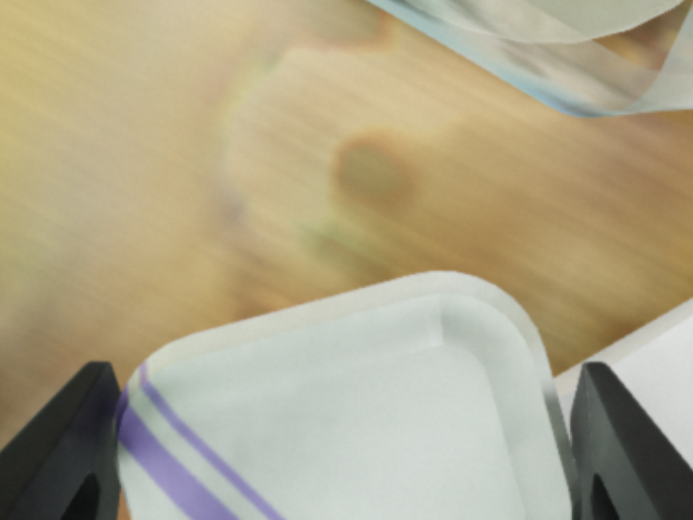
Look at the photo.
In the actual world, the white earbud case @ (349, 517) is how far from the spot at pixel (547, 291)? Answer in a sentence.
As the crow flies, the white earbud case @ (349, 517) to the spot at pixel (547, 291) is 7.6cm.
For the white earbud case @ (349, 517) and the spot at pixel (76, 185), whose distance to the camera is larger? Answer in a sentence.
When the white earbud case @ (349, 517) and the spot at pixel (76, 185) are compared by camera distance, the farther is the spot at pixel (76, 185).
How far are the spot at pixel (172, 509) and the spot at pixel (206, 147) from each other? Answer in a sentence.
The distance from the spot at pixel (172, 509) to the spot at pixel (206, 147) is 8.2cm.
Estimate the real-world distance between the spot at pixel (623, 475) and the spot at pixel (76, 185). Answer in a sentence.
A straight line from the spot at pixel (623, 475) to the spot at pixel (76, 185) would be 12.2cm long.
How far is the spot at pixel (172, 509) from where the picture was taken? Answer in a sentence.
The spot at pixel (172, 509) appears at a camera distance of 11.5cm.
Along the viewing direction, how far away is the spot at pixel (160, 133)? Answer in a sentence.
The scene depth at the spot at pixel (160, 133) is 17.7cm.
